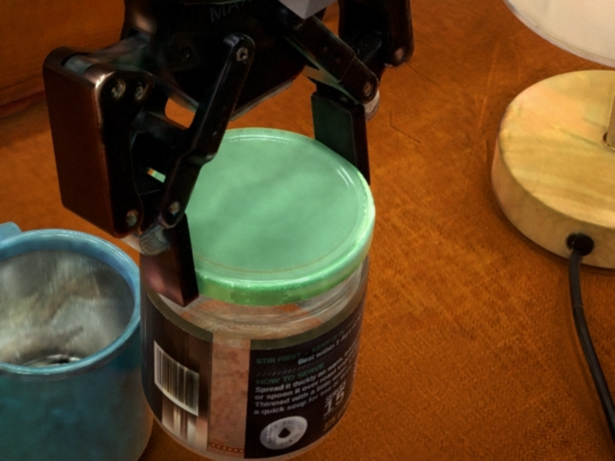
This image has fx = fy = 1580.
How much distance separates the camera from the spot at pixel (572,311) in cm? 73.0 cm
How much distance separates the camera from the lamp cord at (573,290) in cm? 73.6 cm
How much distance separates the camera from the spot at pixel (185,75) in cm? 50.7 cm
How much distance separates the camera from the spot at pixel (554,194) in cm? 77.5 cm
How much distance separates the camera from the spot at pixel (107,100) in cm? 48.1 cm
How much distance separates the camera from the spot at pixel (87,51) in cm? 49.6 cm
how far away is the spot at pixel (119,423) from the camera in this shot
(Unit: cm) 64.8 cm
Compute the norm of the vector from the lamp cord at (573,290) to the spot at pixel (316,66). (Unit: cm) 24.0 cm
